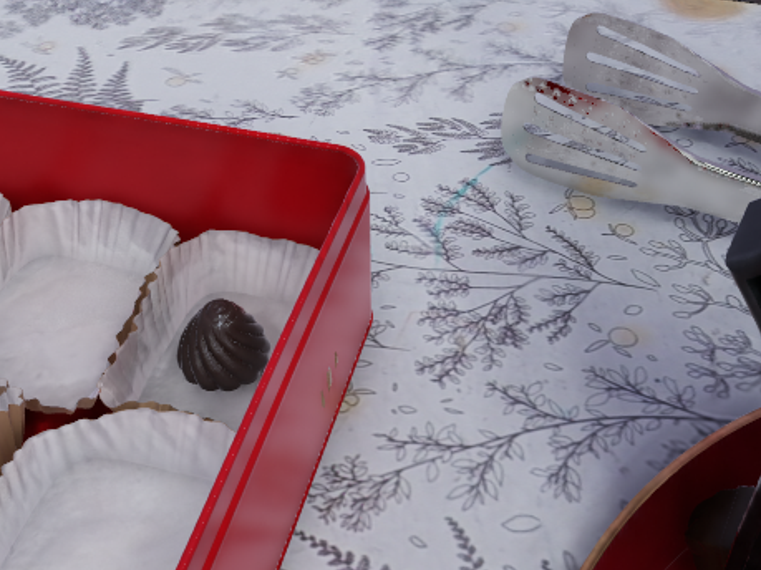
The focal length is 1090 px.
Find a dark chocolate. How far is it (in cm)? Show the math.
Location: (237, 353)
Endpoints: (199, 385), (248, 313)
Size in pixels = sqrt((248 - 199)**2 + (385 - 313)**2) = 87 px
True size ~ 2.7 cm
Depth = focal length * true size / size in pixels = 1090 * 2.7 / 87 = 33.8 cm
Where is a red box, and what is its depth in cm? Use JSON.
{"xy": [249, 514], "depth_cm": 25.4}
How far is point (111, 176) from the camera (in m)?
0.37
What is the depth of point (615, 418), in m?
0.33
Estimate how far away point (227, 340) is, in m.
0.33
